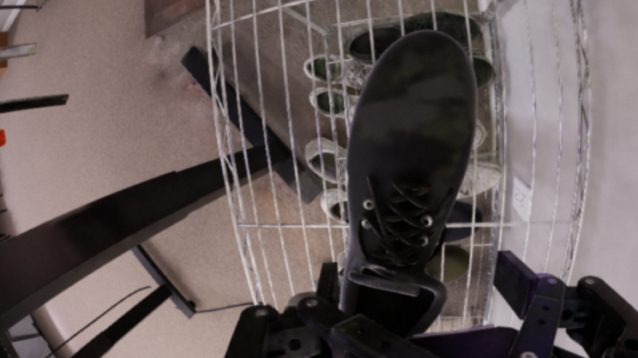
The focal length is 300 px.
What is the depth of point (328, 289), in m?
0.123
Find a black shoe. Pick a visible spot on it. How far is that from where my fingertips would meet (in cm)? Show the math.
Where the fingertips would meet: pixel (414, 266), depth ≈ 16.6 cm
Black shoe: pixel (417, 200), depth ≈ 19.7 cm
Forward = object depth - fingertip depth = 19.7 - 16.6 = 3.1 cm
Right of the fingertips ≈ 0.7 cm
Down from the fingertips ≈ -3.7 cm
Distance = √(forward² + right² + down²) = √(3.1² + 0.7² + (-3.7)²) = 4.9 cm
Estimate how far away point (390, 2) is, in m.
0.717
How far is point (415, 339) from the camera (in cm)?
8.9
